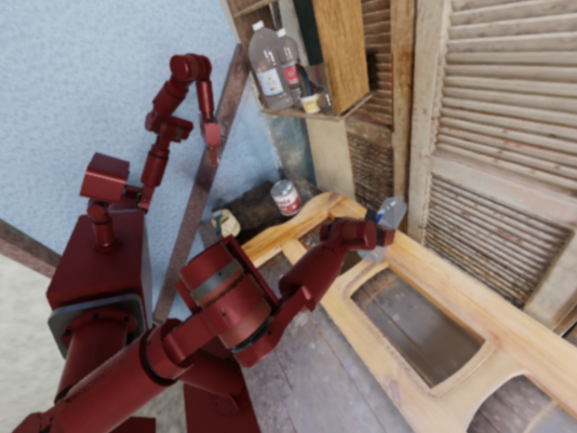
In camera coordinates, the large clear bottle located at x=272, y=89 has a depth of 961 millimeters.
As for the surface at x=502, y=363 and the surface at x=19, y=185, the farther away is the surface at x=19, y=185.
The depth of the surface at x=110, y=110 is 908 millimeters.
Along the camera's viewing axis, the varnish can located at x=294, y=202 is 1080 millimeters out.
